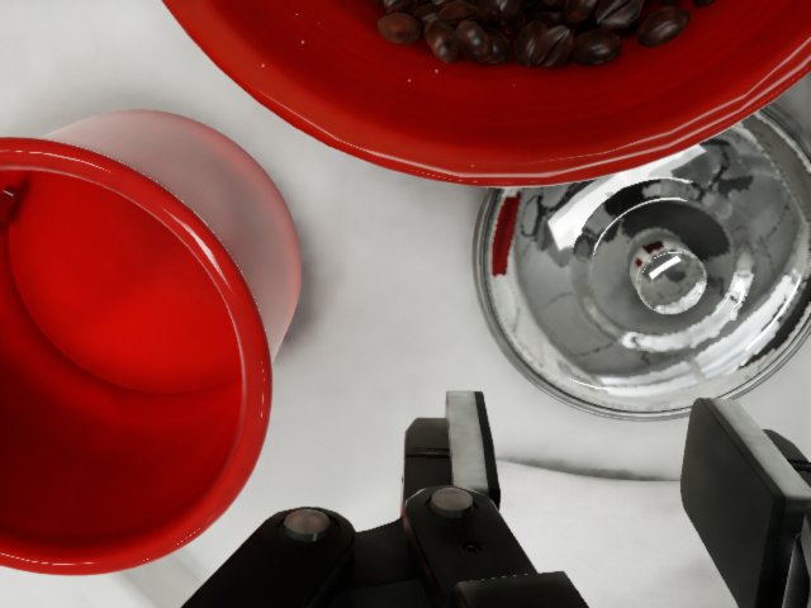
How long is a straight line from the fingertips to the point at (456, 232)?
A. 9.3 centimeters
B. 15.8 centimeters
A. 9.3 centimeters
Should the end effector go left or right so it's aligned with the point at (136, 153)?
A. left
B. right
A. left
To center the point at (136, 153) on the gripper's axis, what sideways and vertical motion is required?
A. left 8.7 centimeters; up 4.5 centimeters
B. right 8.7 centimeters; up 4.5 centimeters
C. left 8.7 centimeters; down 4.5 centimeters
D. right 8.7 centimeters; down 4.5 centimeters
A. left 8.7 centimeters; up 4.5 centimeters
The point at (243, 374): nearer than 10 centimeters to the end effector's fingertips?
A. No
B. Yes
B. Yes
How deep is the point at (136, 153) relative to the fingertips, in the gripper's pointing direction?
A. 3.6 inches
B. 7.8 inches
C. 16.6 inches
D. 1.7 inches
D. 1.7 inches
